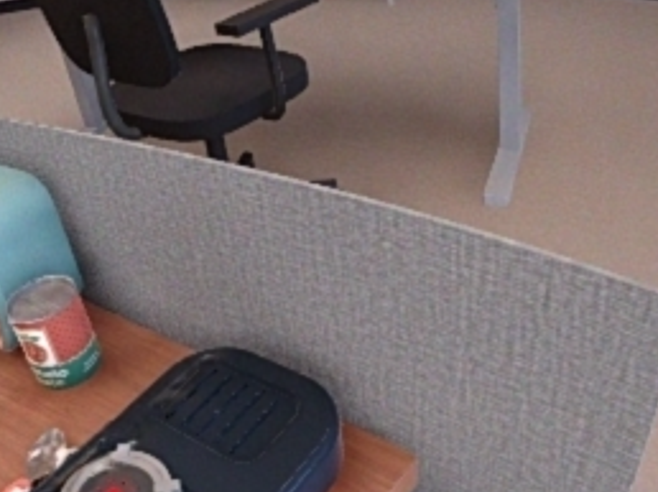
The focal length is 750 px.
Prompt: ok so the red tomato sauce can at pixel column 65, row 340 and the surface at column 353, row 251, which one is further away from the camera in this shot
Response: The red tomato sauce can at pixel column 65, row 340.

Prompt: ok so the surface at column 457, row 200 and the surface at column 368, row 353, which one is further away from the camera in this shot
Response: The surface at column 457, row 200.

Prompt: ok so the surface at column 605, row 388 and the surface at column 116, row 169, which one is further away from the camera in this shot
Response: The surface at column 116, row 169.

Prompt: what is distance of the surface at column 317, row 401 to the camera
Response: Approximately 53.1 centimetres.

